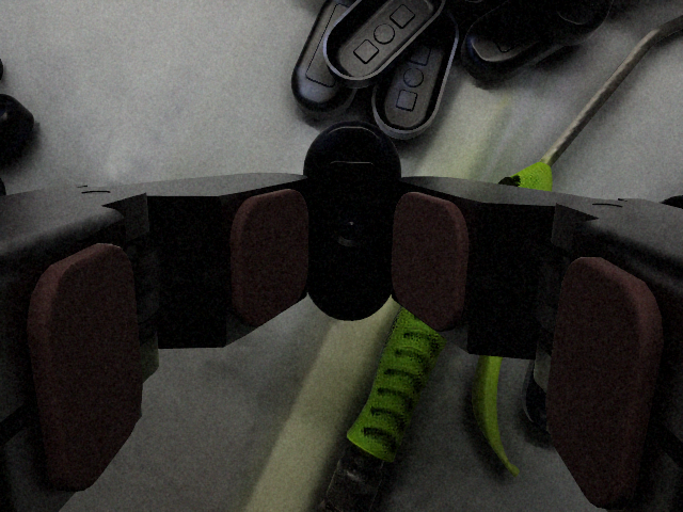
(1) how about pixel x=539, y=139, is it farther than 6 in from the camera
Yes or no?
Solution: Yes
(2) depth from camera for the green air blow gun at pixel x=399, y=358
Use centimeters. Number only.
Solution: 19.9
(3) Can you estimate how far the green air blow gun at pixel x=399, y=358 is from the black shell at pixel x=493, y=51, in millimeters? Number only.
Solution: 131
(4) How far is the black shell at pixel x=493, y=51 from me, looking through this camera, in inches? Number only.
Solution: 8.4
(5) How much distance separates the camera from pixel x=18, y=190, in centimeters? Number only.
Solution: 23.8
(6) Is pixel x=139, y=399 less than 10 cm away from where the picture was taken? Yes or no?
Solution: Yes
